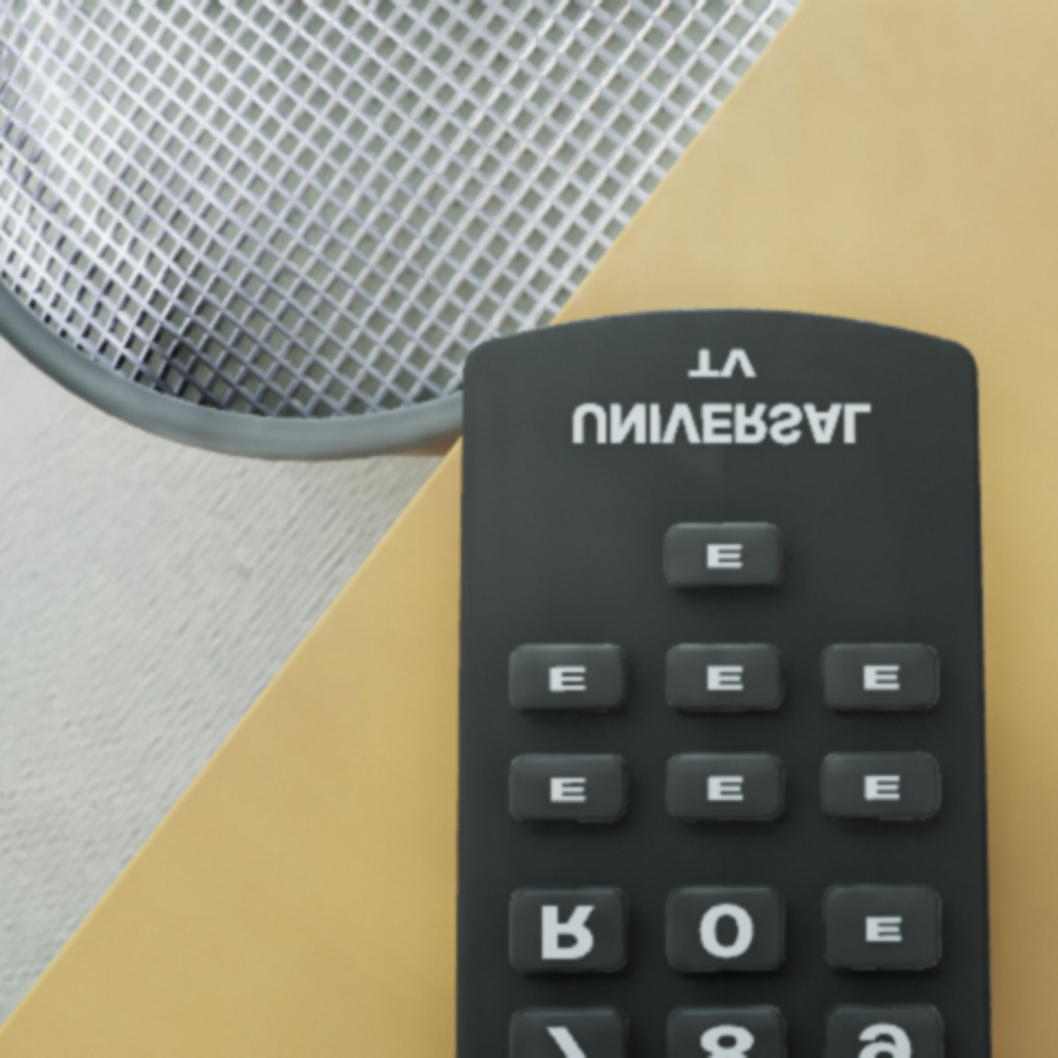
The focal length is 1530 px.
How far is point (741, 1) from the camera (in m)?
0.45
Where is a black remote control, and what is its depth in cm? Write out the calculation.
Location: (807, 776)
Edge pixels: (458, 683), (984, 683)
Size in pixels = 984 - 458 = 526 px
Actual size: about 4.8 cm
Distance = focal length * actual size / size in pixels = 1530 * 4.8 / 526 = 14.0 cm
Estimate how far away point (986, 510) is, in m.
0.19
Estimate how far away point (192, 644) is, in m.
0.97
